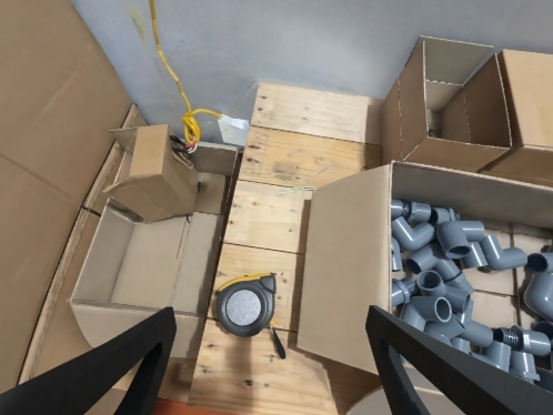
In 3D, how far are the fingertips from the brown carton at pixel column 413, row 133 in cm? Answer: approximately 28.8cm
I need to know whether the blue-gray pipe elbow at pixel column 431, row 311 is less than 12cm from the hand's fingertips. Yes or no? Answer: no
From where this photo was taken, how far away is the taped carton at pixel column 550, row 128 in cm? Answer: approximately 27.2cm
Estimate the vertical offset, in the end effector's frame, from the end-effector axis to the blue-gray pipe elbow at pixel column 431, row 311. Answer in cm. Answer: down 10.0cm
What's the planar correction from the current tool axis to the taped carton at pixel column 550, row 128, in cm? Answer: right 31.7cm; up 8.0cm
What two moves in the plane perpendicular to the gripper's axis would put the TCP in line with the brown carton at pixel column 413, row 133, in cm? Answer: right 17.4cm; up 7.4cm
